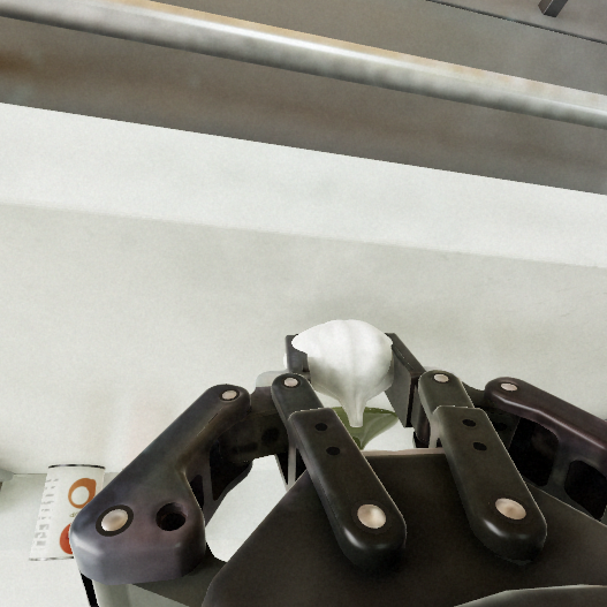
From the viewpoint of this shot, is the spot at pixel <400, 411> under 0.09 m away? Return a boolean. False
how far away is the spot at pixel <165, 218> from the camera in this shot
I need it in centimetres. ~12.3 cm
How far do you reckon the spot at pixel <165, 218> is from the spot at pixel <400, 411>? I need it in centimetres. ~10.4 cm
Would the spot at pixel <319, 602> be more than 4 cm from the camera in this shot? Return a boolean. True
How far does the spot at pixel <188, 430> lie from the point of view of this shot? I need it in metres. ~0.101 m
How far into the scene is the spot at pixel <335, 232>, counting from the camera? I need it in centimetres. ~13.6 cm
